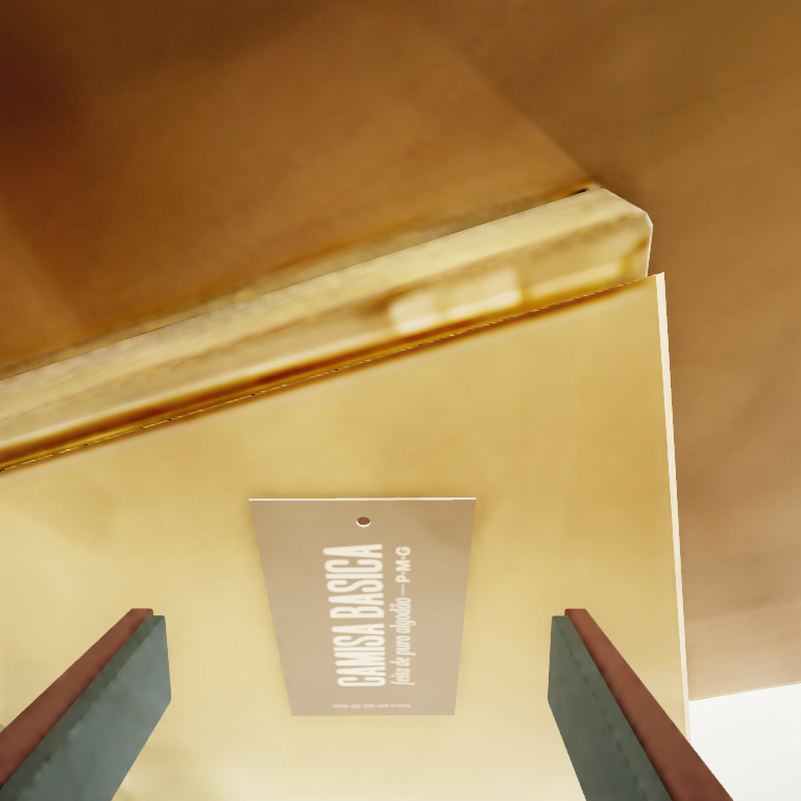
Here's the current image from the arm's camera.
In the gripper's forward direction, the gap from the tips to the brown tag at (363, 652) measures 0.8 inches.
Right now, the surface at (177, 743) is 4.1 inches from the gripper tips.
Before approaching the surface at (343, 544), the arm must first move 0.2 inches left and 0.6 inches up.
To be level with the surface at (0, 574), the gripper must still advance 0.4 inches.
Measured in the wrist cam image, the brown tag at (363, 652)'s vertical distance from the end effector's aim line is 0.9 inches down.
Along the tool axis, the surface at (343, 544) sits beyond the tool tip by 0.2 inches.
The gripper's vertical error to the surface at (0, 574), expressed in its own frame, is 0.2 inches up.
The side of the gripper that the surface at (0, 574) is on is the left.
